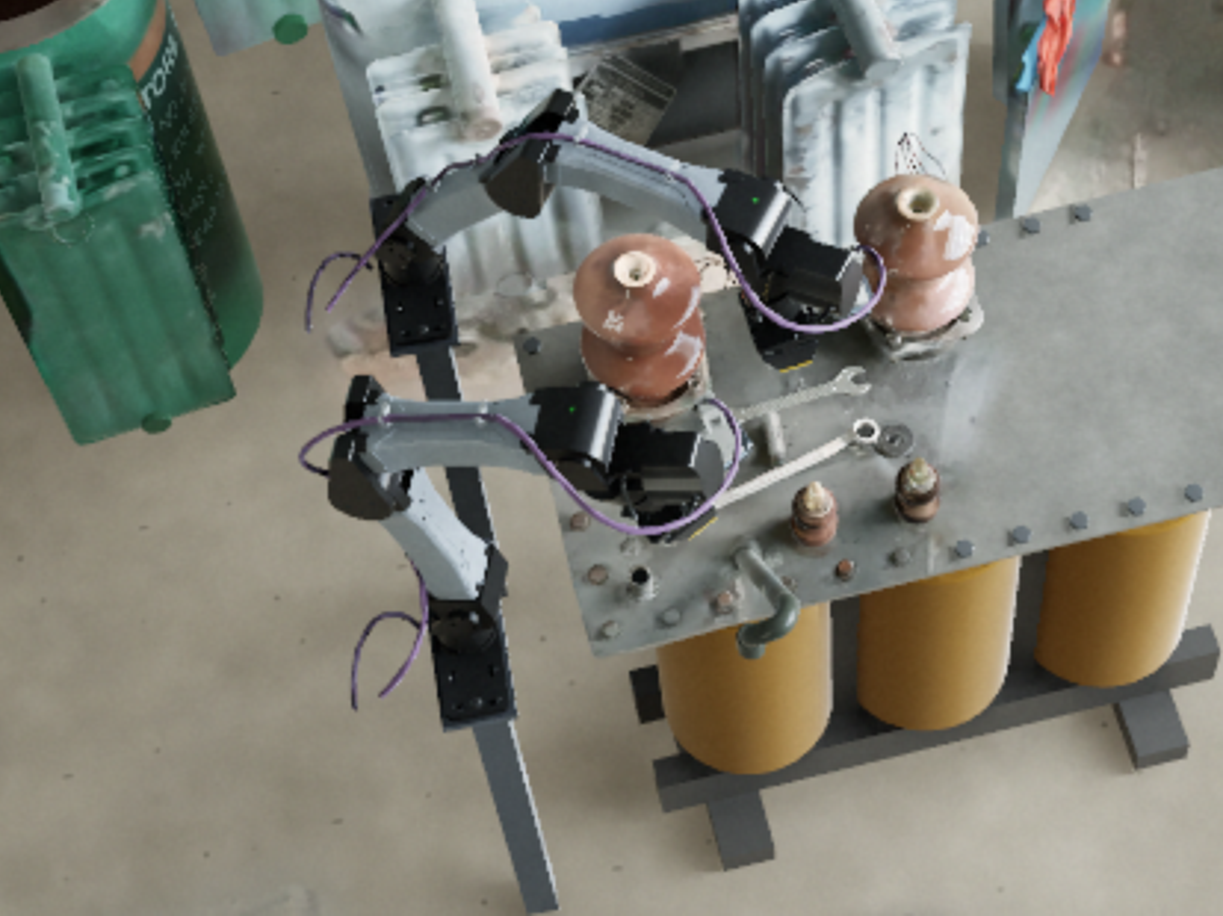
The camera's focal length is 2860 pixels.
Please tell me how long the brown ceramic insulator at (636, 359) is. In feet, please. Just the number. 0.6
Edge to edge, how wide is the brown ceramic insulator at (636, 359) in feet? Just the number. 0.4
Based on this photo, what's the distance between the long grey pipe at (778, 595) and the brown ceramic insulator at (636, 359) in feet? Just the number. 1.3
